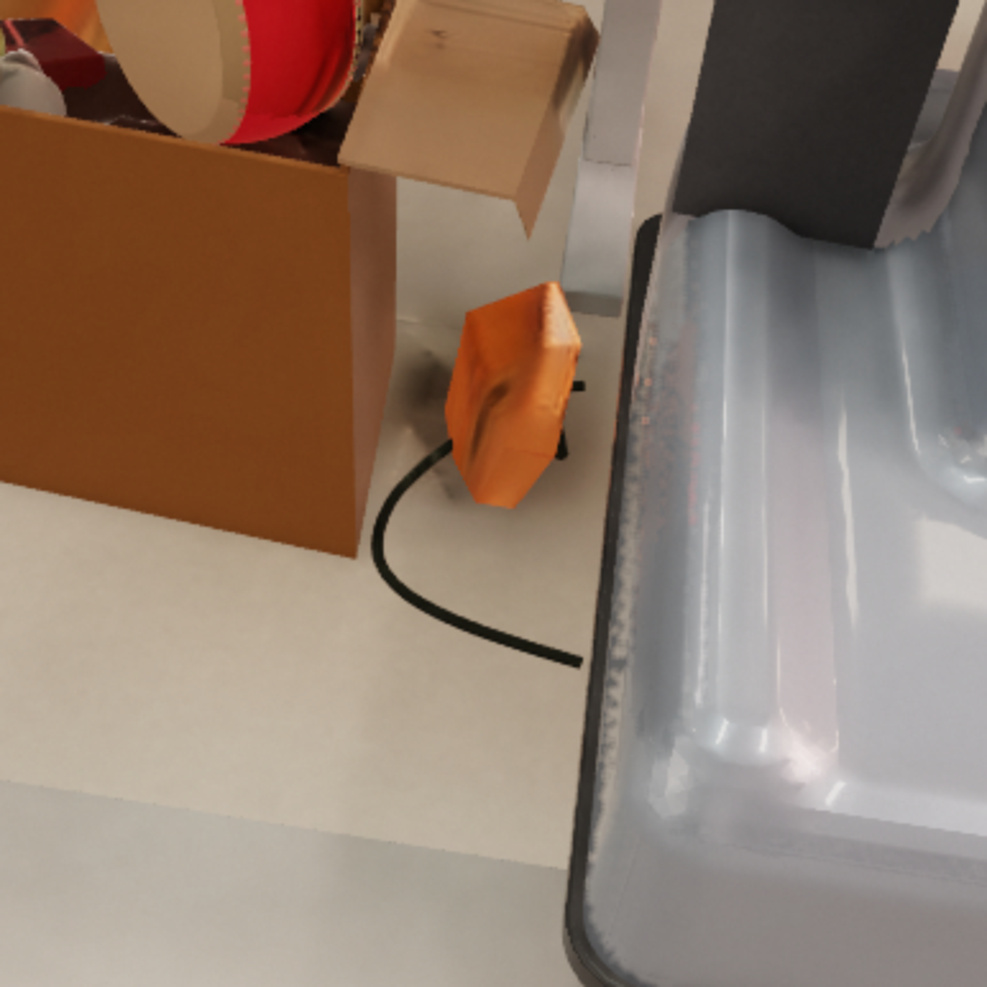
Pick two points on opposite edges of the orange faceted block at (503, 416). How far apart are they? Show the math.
Real span ≈ 20.0 cm
Endpoints: (484, 503), (533, 286)
Span in pixels = √((533 − 484)² + (503 − 286)²) = 222 px
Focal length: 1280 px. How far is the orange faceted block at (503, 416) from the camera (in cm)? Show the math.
Depth = focal length × real span / span in pixels = 1280 × 20.0 / 222 = 115.3 cm
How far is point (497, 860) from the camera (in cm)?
93.9
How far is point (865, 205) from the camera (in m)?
0.860
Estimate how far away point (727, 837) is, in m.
0.608
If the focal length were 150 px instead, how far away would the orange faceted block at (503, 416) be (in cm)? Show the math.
Depth = focal length × real span / span in pixels = 150 × 20.0 / 222 = 13.5 cm
